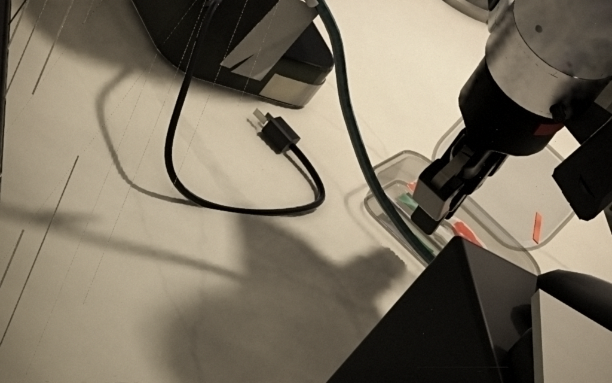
Q: Which is further off, the spot at pixel (404, 342) or the spot at pixel (280, 267)?
A: The spot at pixel (280, 267)
Q: how far between the power cord plug at (287, 143) and the spot at pixel (280, 267)
A: 0.5 ft
Q: From the spot at pixel (364, 220), how far is the spot at pixel (293, 185)?
A: 0.2 ft
Q: Tell me the distance between the camera and the power cord plug at (287, 143).
A: 5.5 ft
Q: From the camera, how far is the spot at pixel (293, 185)?
A: 5.4 ft
Q: Find the distance between the spot at pixel (364, 220) and the camera.
A: 5.5 ft
Q: Please give distance of the spot at pixel (37, 166) from the spot at pixel (404, 342).
A: 1.8 ft
Q: How far is the spot at pixel (297, 213) from me, looking through this camera?
A: 5.3 ft
